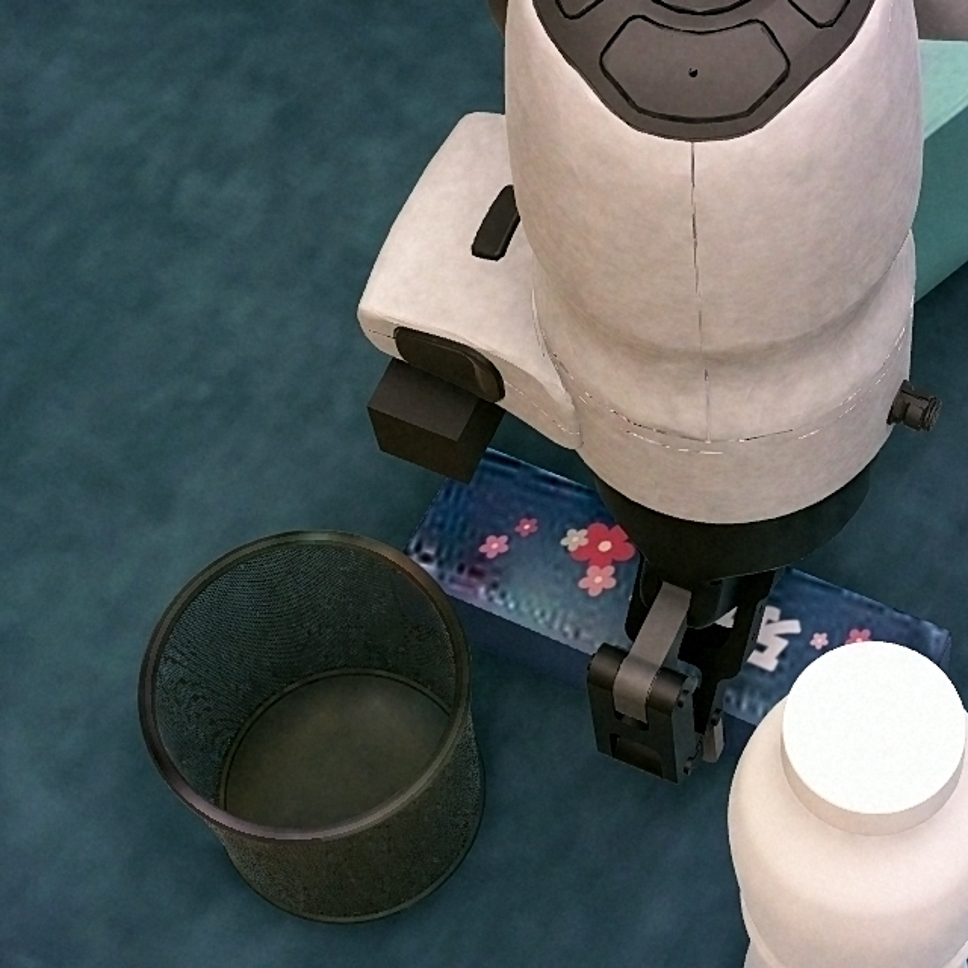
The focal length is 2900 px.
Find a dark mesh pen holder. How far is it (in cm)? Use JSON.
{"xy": [387, 761], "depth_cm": 87.9}
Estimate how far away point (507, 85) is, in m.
0.587
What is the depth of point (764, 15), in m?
0.546
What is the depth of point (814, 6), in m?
0.546
